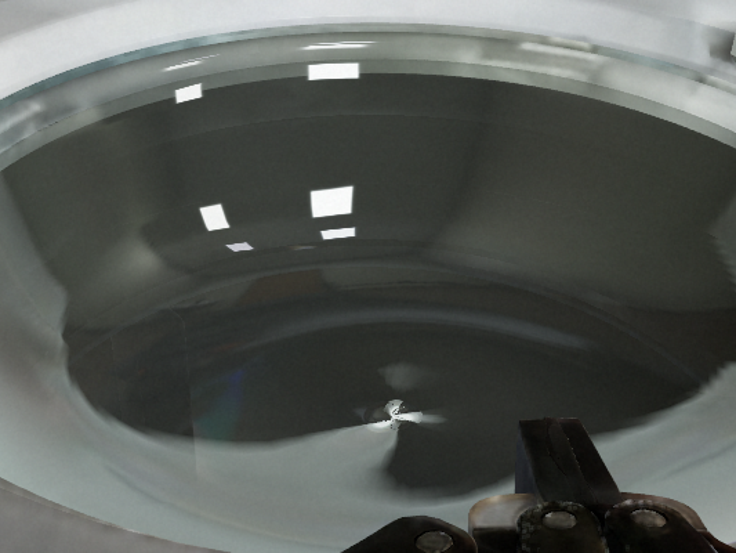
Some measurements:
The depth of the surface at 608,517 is 125 mm.
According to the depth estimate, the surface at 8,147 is 403 mm from the camera.
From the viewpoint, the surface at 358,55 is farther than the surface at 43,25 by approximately 78 mm.
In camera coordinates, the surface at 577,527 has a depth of 121 mm.
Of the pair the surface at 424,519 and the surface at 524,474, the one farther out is the surface at 524,474.
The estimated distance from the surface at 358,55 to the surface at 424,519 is 414 mm.
